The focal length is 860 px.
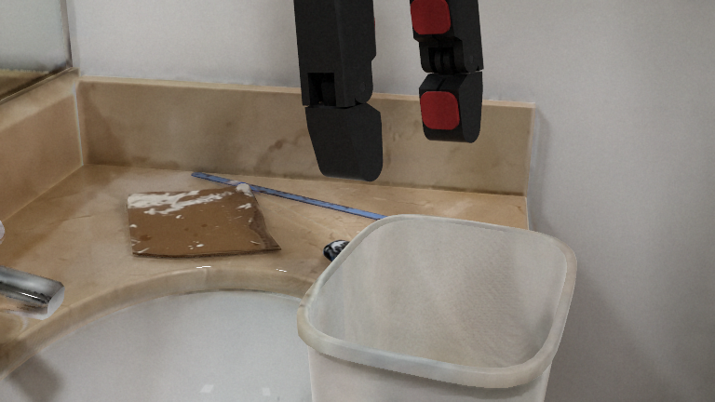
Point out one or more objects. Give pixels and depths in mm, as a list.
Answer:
- chrome tap [26, 290]: 543 mm
- blue hacksaw blade [360, 213]: 867 mm

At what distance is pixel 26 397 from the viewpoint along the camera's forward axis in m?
0.644

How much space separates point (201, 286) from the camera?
756mm

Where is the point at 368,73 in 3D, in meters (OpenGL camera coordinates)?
(0.007, 0.085, -0.567)

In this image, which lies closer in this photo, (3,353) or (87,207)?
(3,353)

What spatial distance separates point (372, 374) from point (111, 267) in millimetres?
393

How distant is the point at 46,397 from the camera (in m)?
0.662

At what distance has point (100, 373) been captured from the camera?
2.319 ft

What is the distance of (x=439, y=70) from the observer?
2.195 ft

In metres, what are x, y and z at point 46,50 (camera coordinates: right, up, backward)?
(-0.333, 0.161, -0.918)

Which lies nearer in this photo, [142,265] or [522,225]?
[142,265]

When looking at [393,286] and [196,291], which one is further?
[196,291]

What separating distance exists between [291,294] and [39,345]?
0.211 m

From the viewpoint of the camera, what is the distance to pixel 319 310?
47.6cm

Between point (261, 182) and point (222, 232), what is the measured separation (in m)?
0.148

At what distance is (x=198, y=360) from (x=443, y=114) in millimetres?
307

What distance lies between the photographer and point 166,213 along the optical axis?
33.41 inches

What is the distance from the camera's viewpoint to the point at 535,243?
54.8cm
